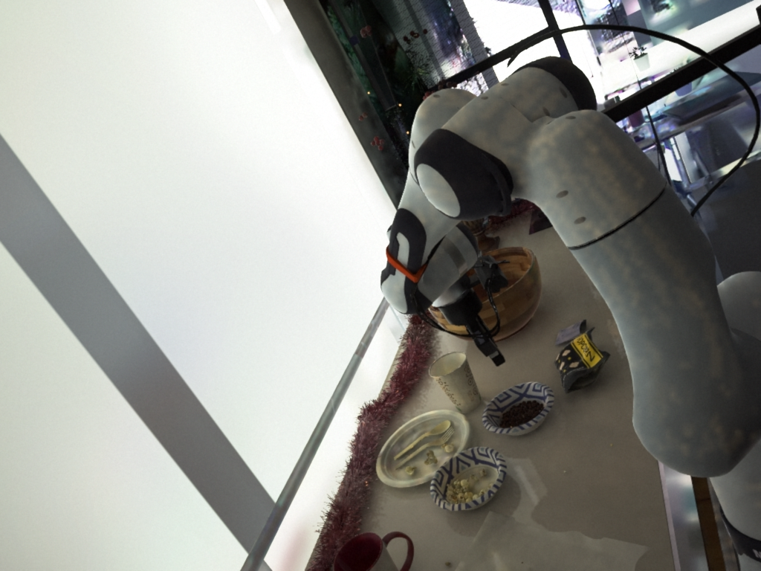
closest to lens, the patterned paper cup near 452,368 or the white mug near 380,559: The white mug
